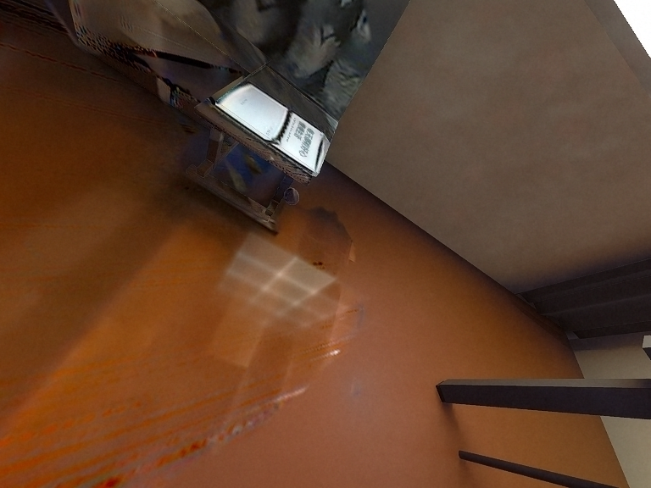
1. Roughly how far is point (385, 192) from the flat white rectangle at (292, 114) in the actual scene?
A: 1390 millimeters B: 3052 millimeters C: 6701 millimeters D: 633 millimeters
D: 633 millimeters
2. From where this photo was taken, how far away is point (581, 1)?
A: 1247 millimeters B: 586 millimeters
B: 586 millimeters
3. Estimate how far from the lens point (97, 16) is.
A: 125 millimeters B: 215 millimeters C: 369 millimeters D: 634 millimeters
D: 634 millimeters
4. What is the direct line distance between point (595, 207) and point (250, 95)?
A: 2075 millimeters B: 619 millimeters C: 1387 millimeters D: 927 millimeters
C: 1387 millimeters
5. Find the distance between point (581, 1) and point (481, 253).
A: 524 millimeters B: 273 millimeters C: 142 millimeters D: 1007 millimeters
D: 1007 millimeters
